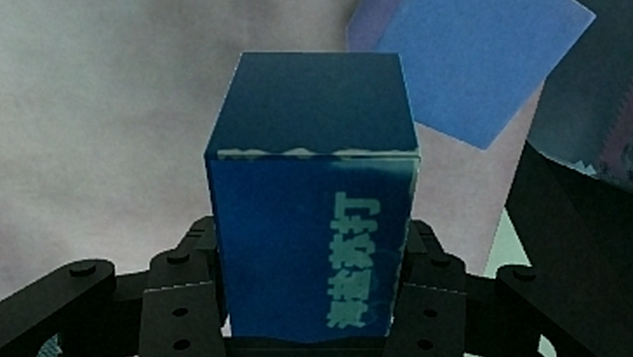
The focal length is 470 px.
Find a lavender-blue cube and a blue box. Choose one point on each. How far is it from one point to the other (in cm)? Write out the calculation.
Lavender-blue cube: at (486, 30), depth ≈ 17.8 cm
Blue box: at (313, 242), depth ≈ 11.2 cm
Offset across the image ≈ 9.1 cm
Depth offset = 17.8 - 11.2 = 6.6 cm
Straight-line distance = √(offset across the image² + depth offset²) = √(9.1² + 6.6²) = 11.2 cm
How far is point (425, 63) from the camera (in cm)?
18.5
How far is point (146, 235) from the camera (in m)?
0.33
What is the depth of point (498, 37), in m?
0.18
